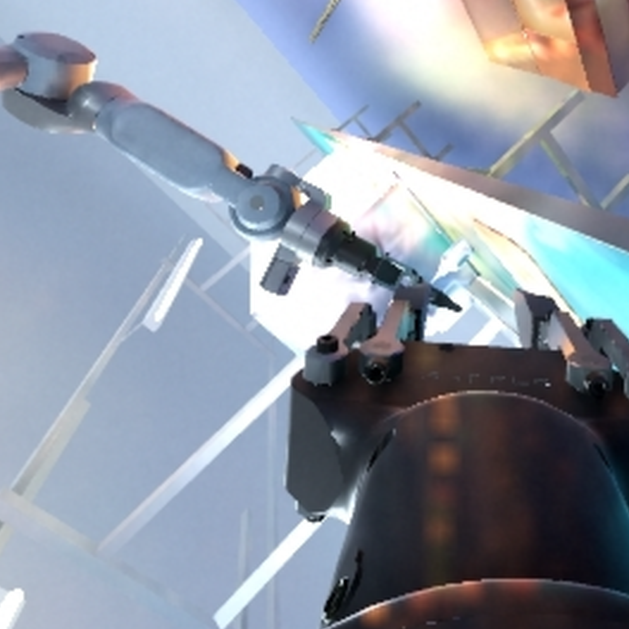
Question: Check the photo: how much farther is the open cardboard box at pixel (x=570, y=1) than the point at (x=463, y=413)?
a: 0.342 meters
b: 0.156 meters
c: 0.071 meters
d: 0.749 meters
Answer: d: 0.749 meters

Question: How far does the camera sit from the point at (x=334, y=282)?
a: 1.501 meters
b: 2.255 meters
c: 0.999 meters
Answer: c: 0.999 meters

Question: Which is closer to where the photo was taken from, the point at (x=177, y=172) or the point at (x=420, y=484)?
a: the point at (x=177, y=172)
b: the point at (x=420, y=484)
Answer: b: the point at (x=420, y=484)

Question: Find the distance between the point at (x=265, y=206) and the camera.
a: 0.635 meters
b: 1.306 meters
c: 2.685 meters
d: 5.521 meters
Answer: a: 0.635 meters

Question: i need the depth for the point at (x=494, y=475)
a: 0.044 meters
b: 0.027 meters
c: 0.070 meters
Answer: c: 0.070 meters

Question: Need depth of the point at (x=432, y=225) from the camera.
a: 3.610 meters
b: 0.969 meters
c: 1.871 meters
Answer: b: 0.969 meters

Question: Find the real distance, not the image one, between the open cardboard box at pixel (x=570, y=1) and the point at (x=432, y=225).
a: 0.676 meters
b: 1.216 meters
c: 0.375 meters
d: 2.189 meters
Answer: a: 0.676 meters

